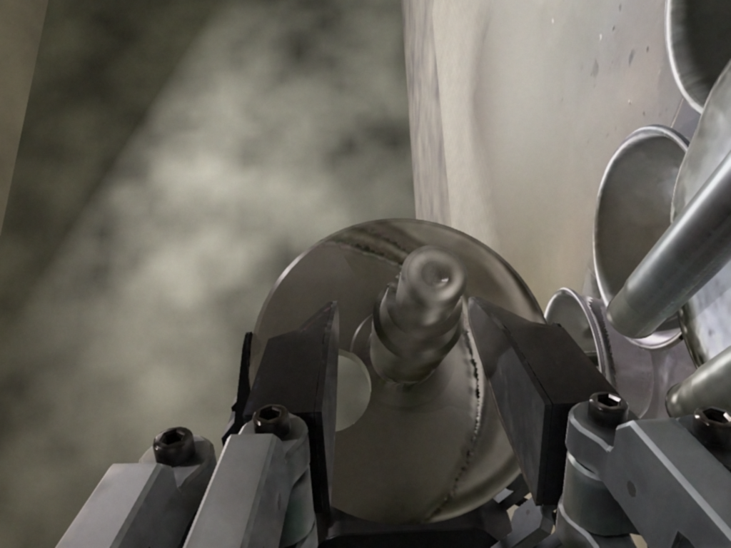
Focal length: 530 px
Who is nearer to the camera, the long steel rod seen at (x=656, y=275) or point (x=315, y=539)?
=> point (x=315, y=539)
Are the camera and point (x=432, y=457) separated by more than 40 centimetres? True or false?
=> false
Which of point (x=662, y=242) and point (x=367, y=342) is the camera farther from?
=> point (x=662, y=242)
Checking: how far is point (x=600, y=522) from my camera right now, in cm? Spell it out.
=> eight centimetres
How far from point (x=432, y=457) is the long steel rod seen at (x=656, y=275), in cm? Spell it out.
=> twelve centimetres
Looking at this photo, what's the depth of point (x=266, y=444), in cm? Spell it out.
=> six centimetres
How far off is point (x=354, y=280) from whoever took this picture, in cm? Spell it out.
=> eighteen centimetres
